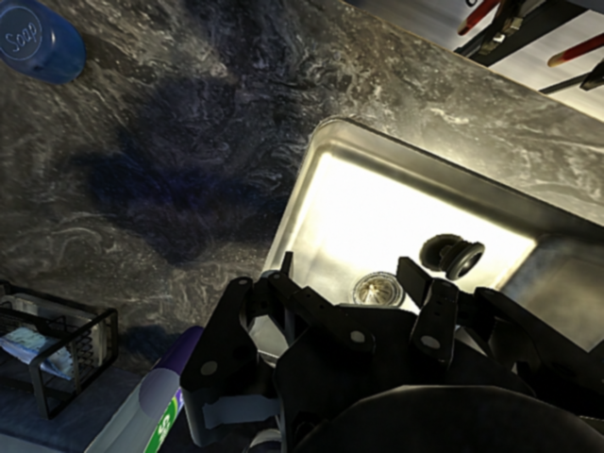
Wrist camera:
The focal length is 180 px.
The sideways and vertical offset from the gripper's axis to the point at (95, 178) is 31 cm left and 7 cm up.
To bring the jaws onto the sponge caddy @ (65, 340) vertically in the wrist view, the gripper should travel 14 cm down.
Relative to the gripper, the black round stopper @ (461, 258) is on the right.
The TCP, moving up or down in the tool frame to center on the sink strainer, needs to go 20 cm down.
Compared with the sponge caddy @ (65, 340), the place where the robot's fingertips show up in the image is higher.
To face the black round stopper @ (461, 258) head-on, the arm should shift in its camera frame down.
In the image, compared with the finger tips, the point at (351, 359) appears lower.
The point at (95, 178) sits 33 cm from the gripper's fingertips.
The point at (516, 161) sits 23 cm from the gripper's fingertips.
